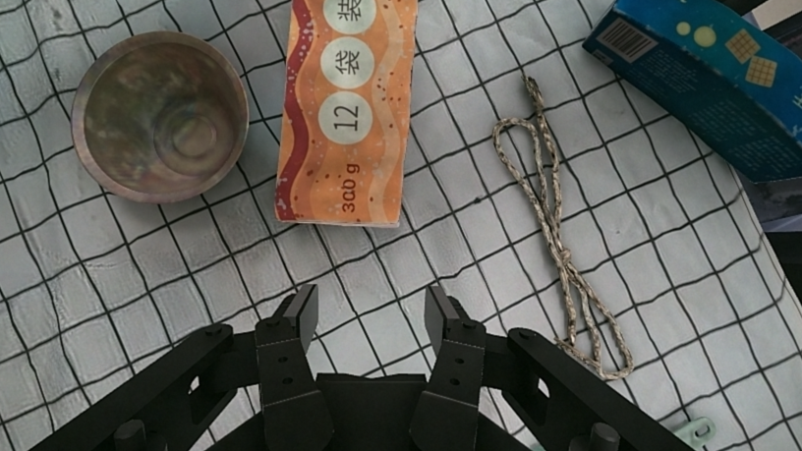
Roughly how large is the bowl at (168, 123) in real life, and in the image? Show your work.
Physical span ≈ 13.1 cm
Edges: (71, 117), (248, 117)
Apparent span = 248 − 71 = 177 px
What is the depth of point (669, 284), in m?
0.27
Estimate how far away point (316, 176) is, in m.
0.22
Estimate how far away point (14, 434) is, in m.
0.26
